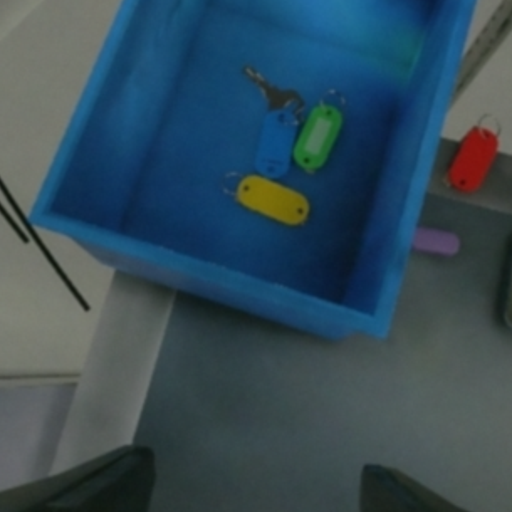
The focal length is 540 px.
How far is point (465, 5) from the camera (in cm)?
27.0
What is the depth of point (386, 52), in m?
0.38
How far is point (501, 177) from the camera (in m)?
0.37
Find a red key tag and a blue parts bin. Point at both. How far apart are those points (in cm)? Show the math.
Red key tag: at (482, 153), depth ≈ 36.5 cm
Blue parts bin: at (163, 109), depth ≈ 36.4 cm
Offset in the image plane ≈ 21.6 cm
Depth offset = 36.5 - 36.4 = 0.1 cm
Straight-line distance = √(offset in the image plane² + depth offset²) = √(21.6² + 0.1²) = 21.6 cm
